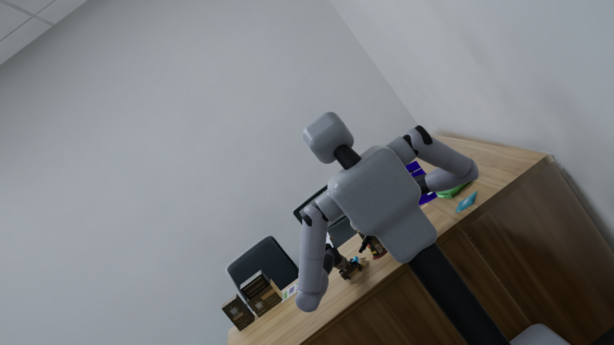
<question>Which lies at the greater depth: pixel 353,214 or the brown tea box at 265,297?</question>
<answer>brown tea box at 265,297</answer>
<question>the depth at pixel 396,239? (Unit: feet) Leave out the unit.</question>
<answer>7.3</answer>
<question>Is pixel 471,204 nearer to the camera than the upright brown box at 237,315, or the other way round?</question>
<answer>pixel 471,204</answer>
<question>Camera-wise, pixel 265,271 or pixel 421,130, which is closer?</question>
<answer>pixel 421,130</answer>
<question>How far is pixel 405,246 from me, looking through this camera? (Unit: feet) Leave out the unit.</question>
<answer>7.3</answer>
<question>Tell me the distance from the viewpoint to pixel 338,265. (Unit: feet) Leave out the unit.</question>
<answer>8.7</answer>
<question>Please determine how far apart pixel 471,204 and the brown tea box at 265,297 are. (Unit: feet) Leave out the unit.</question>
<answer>3.7</answer>
